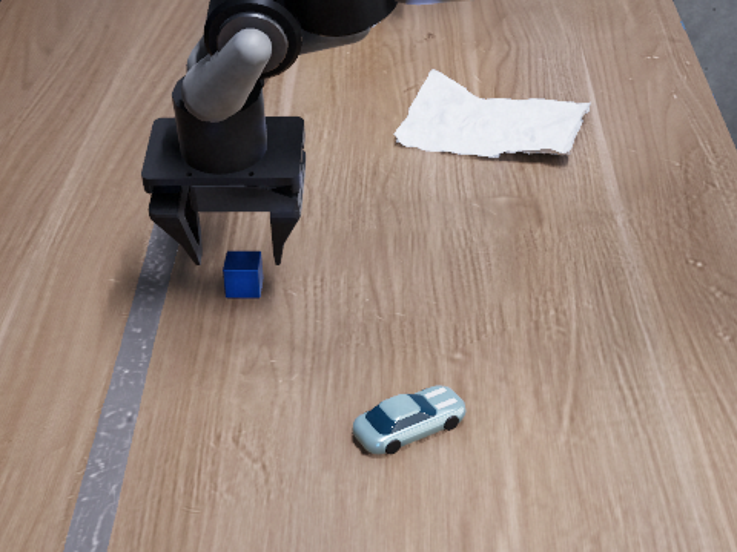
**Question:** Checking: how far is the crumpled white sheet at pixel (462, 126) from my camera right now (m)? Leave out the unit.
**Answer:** 1.102

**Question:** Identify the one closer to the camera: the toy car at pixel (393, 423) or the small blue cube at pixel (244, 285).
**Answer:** toy car

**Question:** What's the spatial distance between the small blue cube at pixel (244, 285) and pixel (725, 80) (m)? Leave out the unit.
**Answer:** 1.151

